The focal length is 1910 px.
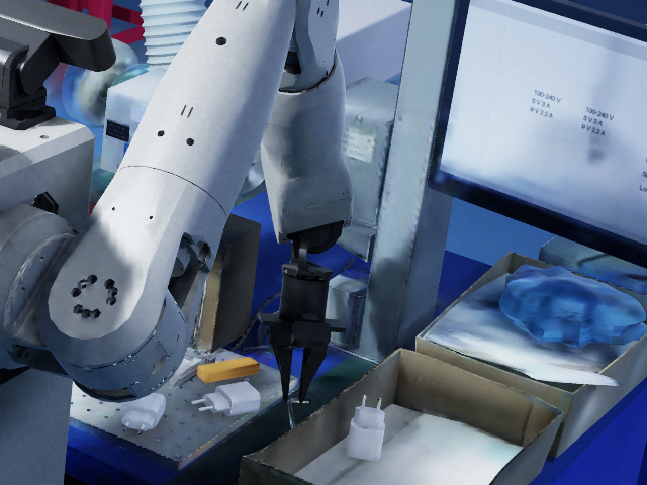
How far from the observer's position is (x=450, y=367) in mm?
2351

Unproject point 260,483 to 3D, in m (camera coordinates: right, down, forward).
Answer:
(-0.069, 0.264, 2.088)

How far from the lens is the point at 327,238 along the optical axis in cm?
229.2

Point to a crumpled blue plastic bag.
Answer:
[563, 307]

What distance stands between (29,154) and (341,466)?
652 mm

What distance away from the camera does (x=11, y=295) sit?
67.87 inches

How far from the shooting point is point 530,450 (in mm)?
2195

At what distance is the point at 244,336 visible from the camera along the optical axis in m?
2.509

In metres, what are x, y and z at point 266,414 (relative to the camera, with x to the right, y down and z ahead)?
(-0.070, 0.212, 2.352)

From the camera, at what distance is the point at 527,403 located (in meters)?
2.297

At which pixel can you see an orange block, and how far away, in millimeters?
(221, 371), 2390 millimeters

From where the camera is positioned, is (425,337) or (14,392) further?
(425,337)

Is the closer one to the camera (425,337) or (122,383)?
(122,383)

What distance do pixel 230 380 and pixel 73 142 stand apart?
0.637 m

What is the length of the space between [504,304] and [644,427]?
39.9 centimetres

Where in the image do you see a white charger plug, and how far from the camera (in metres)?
[224,401], 2.305 metres

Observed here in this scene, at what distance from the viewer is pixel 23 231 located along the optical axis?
1.744 meters

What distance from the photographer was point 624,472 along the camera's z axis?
9.017ft

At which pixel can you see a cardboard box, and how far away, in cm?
(427,376), 237.2 cm

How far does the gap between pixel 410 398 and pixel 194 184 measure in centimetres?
71.6

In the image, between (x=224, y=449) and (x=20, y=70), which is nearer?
(x=20, y=70)
